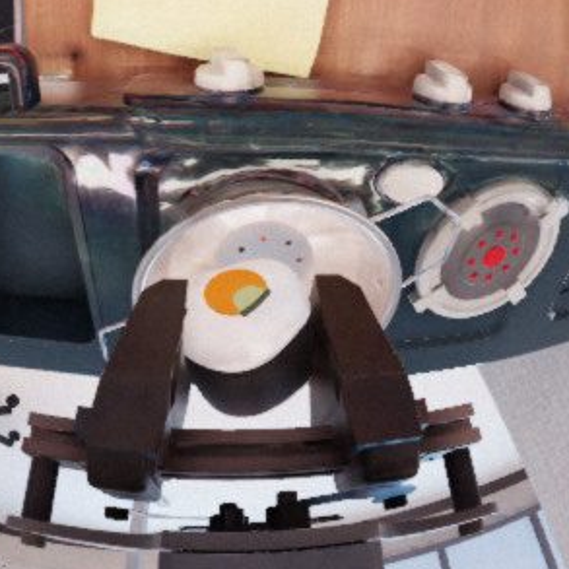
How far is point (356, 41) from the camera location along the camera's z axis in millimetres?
167

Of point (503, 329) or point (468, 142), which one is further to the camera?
point (503, 329)

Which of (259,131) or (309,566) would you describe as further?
(259,131)

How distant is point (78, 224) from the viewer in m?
0.160

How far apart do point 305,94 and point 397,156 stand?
0.044 m

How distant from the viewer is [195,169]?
15.6cm

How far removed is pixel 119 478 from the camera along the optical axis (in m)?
0.075

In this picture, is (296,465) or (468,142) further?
(468,142)

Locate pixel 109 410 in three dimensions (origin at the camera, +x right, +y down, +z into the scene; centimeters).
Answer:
(-3.3, 2.7, 8.0)

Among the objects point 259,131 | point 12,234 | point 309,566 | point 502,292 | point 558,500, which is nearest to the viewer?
point 309,566

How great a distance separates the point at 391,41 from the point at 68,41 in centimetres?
14.5

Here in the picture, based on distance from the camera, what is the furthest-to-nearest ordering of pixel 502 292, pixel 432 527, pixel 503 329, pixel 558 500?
1. pixel 558 500
2. pixel 503 329
3. pixel 502 292
4. pixel 432 527

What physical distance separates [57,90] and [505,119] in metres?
0.193

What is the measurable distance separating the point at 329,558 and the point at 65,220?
0.195 m

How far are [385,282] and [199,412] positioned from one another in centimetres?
161.1

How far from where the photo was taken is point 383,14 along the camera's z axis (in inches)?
6.31

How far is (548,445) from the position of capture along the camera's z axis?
376 millimetres

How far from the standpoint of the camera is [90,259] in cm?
17.3

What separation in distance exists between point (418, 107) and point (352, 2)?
0.054 meters

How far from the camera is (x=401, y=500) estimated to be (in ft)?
0.271

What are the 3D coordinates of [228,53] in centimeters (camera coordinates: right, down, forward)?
(-2.0, -8.4, 14.3)

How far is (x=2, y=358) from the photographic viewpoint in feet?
0.715

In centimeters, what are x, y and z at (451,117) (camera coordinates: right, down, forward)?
(6.9, -6.3, 15.9)
